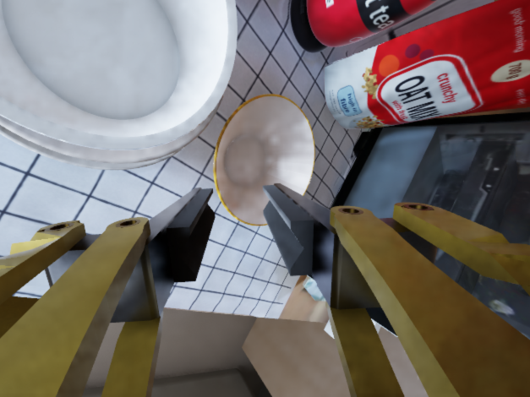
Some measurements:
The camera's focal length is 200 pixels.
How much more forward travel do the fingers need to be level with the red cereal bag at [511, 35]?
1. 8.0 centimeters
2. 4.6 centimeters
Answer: 1
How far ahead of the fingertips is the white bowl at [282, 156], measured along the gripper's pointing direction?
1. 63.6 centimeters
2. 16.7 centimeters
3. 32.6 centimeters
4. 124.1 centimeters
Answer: 2
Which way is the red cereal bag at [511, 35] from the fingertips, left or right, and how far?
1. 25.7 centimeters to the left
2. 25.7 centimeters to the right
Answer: 2
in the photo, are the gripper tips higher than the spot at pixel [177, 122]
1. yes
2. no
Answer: 2
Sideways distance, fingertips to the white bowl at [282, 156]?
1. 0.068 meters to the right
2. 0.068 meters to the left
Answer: 1
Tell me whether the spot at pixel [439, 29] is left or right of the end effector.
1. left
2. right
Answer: 2
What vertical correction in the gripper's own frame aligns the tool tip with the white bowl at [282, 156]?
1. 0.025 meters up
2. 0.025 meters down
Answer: 1
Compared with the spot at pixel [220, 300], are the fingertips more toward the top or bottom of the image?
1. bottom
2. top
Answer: 2
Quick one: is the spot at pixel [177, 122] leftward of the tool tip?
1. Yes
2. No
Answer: 1
